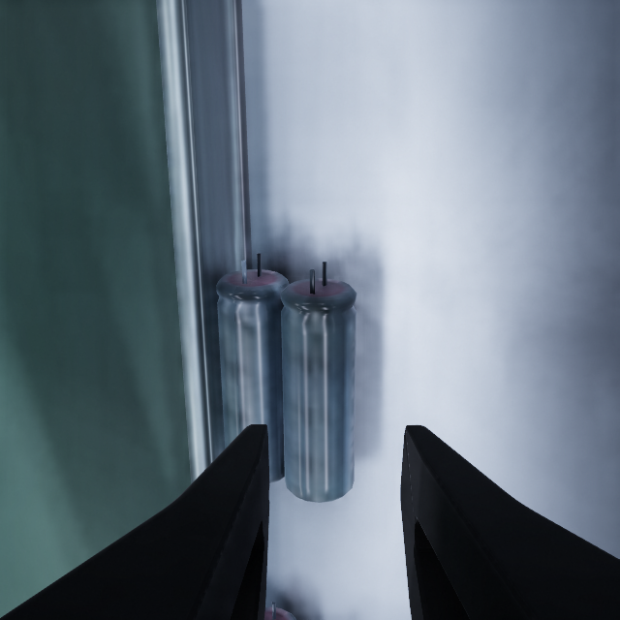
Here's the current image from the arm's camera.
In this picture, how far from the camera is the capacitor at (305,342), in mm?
128 mm

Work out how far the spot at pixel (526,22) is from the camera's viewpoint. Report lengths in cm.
11.2 cm

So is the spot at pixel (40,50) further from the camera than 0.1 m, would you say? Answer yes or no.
yes

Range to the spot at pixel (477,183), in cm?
12.3 cm

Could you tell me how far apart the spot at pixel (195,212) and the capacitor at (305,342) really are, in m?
0.029 m

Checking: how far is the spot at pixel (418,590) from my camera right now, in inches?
3.9 in

